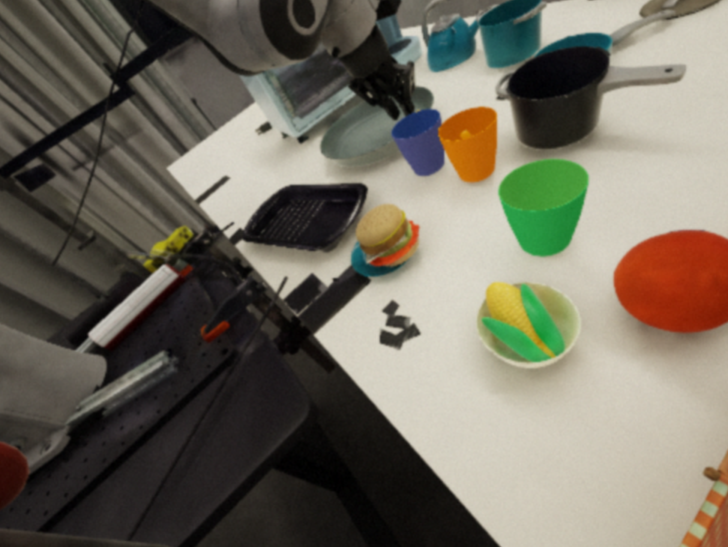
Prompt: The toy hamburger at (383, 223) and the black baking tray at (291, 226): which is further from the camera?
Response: The black baking tray.

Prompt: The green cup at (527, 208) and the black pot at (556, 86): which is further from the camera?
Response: The black pot.

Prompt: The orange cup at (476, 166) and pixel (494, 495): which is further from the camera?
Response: The orange cup at (476, 166).

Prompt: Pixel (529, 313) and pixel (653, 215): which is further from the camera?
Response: Pixel (653, 215).

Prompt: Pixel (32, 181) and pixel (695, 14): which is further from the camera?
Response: Pixel (32, 181).

